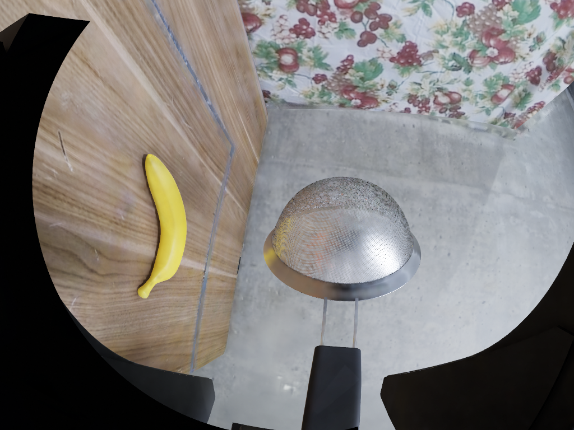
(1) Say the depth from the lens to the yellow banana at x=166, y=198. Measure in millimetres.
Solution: Looks like 306 millimetres.
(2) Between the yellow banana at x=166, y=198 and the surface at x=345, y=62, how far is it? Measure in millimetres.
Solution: Around 567 millimetres, point to point.
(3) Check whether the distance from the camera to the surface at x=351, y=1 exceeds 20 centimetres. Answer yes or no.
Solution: Yes
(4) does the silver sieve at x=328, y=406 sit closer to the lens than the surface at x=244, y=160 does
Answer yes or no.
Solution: Yes
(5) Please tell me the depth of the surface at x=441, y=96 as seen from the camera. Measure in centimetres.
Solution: Its depth is about 66.6 centimetres.
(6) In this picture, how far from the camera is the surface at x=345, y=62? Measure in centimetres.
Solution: The depth is 62.3 centimetres.
